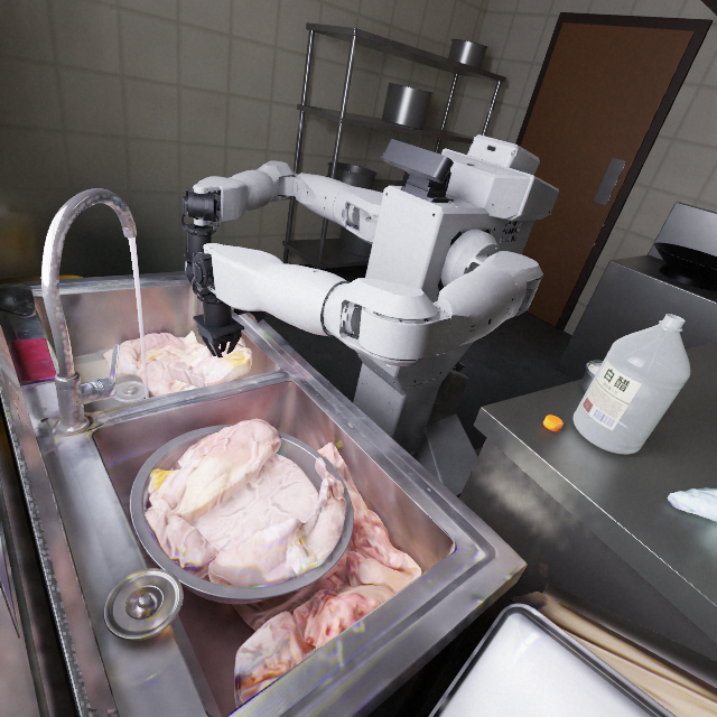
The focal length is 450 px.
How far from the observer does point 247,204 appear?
122.9 centimetres

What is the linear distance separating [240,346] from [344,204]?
51.6cm

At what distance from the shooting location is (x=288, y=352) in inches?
44.04

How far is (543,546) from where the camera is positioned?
1012 mm

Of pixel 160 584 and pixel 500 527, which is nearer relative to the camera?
pixel 160 584

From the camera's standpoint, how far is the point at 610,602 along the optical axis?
35.24 inches

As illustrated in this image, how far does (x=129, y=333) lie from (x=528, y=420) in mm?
1107

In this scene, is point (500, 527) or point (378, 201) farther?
point (378, 201)

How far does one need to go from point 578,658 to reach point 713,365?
4.676 ft

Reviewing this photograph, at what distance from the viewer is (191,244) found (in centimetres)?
112.1

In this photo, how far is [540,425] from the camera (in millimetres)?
1063

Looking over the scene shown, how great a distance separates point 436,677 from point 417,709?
13.8 cm

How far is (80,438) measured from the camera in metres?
0.755

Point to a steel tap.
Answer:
[68, 412]

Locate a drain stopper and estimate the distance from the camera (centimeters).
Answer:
(133, 607), 53.9 centimeters

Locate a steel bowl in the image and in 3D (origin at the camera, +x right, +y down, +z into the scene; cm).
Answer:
[295,448], at (-12.9, 18.4, 92.7)

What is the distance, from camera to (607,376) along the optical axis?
0.980 metres

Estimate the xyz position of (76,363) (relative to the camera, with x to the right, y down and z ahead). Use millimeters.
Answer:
(-760, 14, 1225)

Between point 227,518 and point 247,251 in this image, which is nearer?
point 227,518

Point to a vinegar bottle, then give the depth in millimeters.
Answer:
(611,399), 974 millimeters

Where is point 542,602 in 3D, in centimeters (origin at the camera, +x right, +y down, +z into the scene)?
(29.2, 38.6, 71.9)
